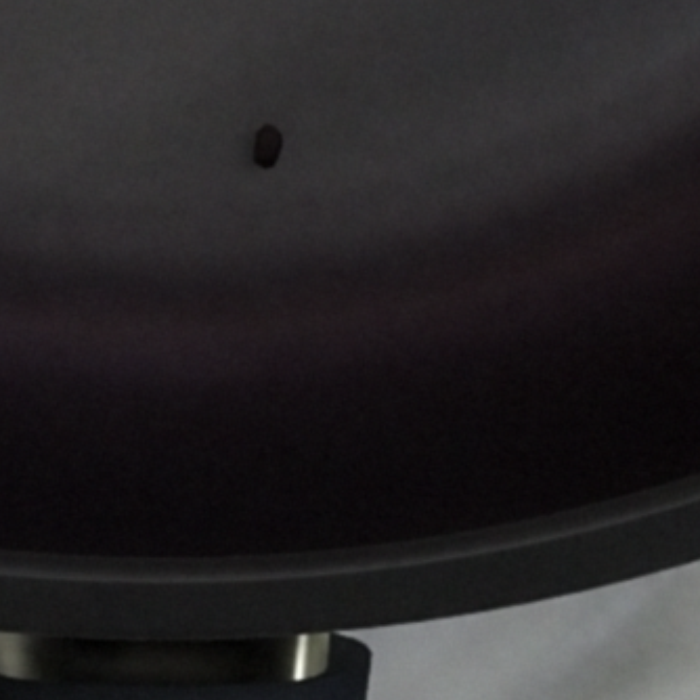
> Estimate depth: pixel (11, 338). I need it in cm. Tell me briefly.
About 14.6 cm.
> Depth to pixel (654, 304), please. I need it in cm. Tell me briefly.
About 14.7 cm.
> I wonder if pixel (625, 510) is further away from the camera than pixel (26, 17). (Y/N)
N
> what is distance of pixel (227, 455) to the camera
I need it in cm. Answer in a sentence.
The depth is 13.3 cm.
> Pixel (506, 520) is how far from the camera (cm)? Tell me briefly.
Roughly 11.9 cm.
